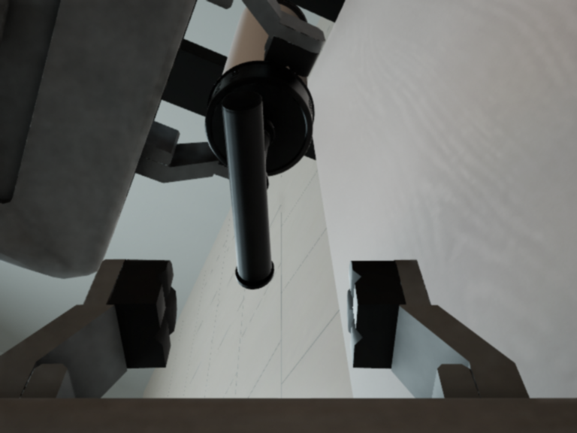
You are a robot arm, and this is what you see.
How far off is point (569, 352) from the white air pump at (279, 134), in metres?
roughly 0.164 m
Find which of the white air pump at (279, 134) and point (570, 89) lies farther from the camera.
point (570, 89)
Work out how far point (291, 149) is from the camera's viewpoint. Report lengths in metres.
roughly 0.217 m
How far away does point (496, 222) sit from the point where this was shot, in metres?
roughly 0.360 m
What's the depth of point (499, 40) in this frame, in metres?
roughly 0.436 m
depth from camera for point (4, 182)
Report lengths in metres.
roughly 0.236 m
